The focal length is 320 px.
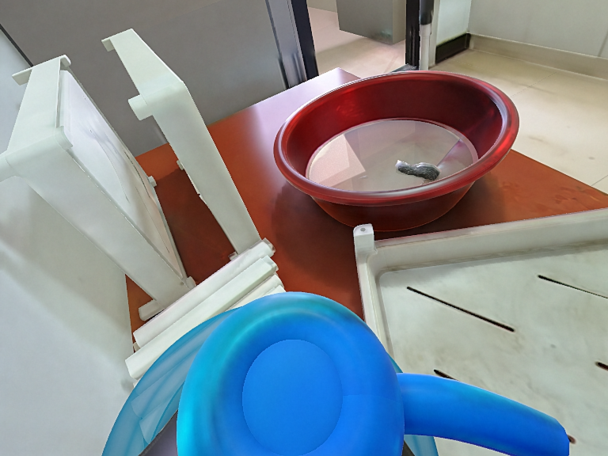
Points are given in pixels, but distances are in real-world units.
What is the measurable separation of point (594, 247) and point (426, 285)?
0.712 ft

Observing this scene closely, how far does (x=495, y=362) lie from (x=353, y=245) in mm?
241

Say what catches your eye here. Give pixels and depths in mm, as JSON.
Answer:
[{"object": "red basin", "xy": [339, 125], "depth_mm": 666}, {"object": "white tray", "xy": [156, 89], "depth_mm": 337}, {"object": "white bar", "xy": [226, 271], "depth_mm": 482}]

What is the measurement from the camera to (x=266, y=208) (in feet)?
2.02

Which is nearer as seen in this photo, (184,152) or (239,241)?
(184,152)

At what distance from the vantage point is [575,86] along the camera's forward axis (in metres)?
1.47

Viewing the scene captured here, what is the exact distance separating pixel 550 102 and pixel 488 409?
1861 millimetres

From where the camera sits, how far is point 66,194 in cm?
33.6

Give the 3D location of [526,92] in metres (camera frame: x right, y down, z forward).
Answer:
(1.066, -0.652, 1.529)

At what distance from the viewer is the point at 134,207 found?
1.500ft

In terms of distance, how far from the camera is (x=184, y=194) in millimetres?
708

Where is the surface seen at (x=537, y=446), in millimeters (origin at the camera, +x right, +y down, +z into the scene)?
(32, 30, 44)

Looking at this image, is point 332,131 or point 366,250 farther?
point 332,131

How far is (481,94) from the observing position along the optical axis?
52.0 cm

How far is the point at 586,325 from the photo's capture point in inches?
13.91

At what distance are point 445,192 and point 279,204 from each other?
0.32 m

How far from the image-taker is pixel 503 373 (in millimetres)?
342
